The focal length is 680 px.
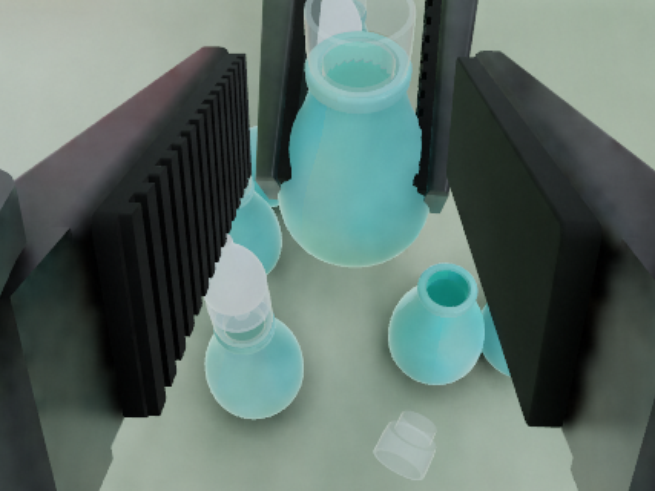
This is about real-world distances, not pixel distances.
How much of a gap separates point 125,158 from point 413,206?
0.307 feet

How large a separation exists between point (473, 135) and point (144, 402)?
0.179 feet

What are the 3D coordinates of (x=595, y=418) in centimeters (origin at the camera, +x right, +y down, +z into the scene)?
(2.1, 1.3, 5.2)

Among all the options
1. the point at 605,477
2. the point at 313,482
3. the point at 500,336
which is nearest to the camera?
the point at 605,477

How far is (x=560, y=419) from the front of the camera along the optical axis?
0.060 m

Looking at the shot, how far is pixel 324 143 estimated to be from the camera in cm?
13.7

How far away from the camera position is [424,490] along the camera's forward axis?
24.9 centimetres

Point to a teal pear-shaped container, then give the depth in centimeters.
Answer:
(442, 341), 24.2 centimeters

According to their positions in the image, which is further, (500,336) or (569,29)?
(569,29)

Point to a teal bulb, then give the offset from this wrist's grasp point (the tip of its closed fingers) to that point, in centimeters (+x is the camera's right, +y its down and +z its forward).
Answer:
[371,195], offset (0.6, 1.1, 2.9)

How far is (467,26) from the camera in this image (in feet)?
0.483

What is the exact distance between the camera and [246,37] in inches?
15.15

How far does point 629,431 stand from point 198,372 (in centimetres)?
24.3

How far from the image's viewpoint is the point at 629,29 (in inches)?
15.19

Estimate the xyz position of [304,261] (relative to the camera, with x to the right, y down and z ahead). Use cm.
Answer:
(-1.0, 0.7, 30.3)

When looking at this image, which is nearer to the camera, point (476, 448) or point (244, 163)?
point (244, 163)

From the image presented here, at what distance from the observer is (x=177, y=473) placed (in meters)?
0.253

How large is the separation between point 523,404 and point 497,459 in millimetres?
208

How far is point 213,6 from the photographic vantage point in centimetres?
40.0
